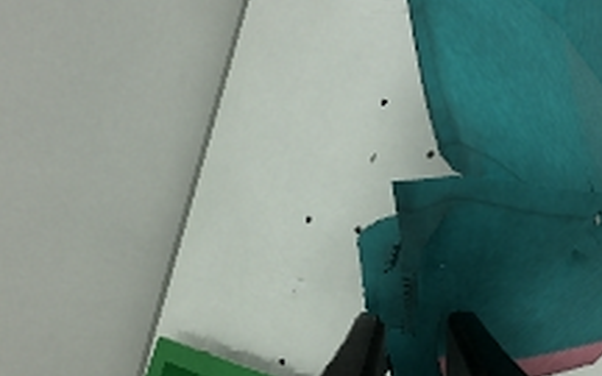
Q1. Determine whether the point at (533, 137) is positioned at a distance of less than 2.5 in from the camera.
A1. no

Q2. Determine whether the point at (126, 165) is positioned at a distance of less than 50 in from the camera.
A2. yes

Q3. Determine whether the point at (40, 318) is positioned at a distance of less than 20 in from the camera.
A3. no

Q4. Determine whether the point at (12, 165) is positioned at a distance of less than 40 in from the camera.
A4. yes

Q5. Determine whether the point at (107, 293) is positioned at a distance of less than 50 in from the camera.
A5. yes

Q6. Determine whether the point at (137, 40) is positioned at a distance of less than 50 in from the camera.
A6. yes

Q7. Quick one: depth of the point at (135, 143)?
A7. roughly 28.0 in

